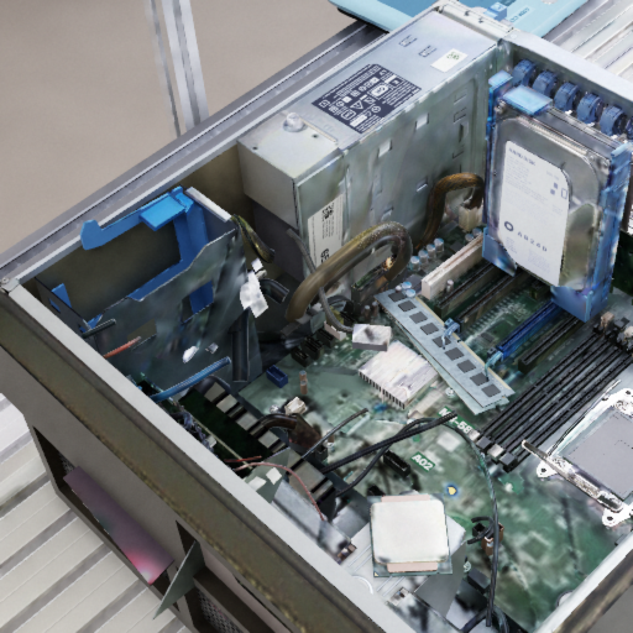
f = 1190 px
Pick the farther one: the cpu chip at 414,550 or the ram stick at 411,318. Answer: ram stick
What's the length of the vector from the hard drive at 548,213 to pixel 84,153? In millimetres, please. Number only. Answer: 1439
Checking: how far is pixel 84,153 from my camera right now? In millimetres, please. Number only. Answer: 2138
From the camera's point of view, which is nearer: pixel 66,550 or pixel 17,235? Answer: pixel 66,550
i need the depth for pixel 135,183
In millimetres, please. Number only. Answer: 1086
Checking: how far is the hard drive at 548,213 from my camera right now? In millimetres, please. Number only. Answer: 839
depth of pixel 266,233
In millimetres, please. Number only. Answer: 899
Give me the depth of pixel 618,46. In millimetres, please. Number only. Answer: 1160
